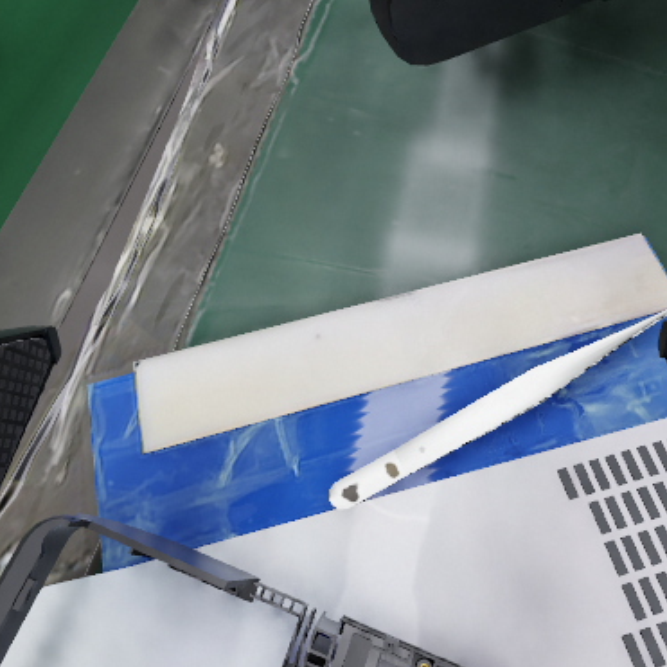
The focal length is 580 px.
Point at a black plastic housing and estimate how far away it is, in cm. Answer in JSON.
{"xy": [360, 637], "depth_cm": 15.4}
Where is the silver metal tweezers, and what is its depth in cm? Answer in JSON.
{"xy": [547, 378], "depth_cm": 18.6}
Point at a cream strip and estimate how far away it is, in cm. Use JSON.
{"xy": [486, 311], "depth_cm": 20.7}
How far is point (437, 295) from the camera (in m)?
0.211
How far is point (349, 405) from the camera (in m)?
0.193
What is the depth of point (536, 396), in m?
0.184
